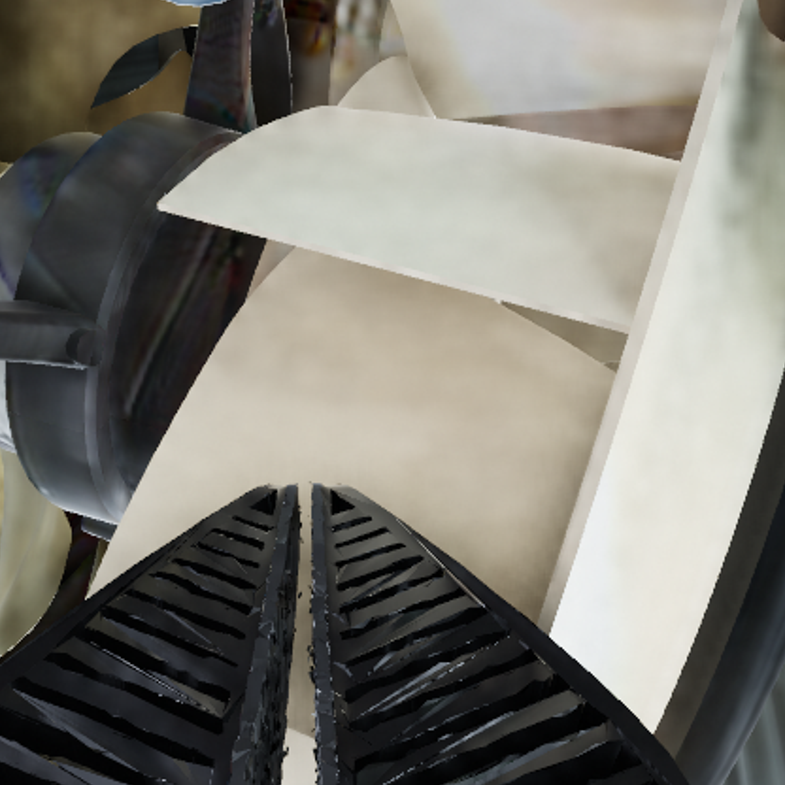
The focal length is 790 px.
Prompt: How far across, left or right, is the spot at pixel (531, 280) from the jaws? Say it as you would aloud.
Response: Twenty-six millimetres right.

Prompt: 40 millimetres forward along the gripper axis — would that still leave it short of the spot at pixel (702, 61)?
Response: Yes.

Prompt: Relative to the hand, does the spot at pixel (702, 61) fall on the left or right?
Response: Right.

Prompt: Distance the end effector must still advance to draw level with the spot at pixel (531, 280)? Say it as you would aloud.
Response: Eight millimetres.

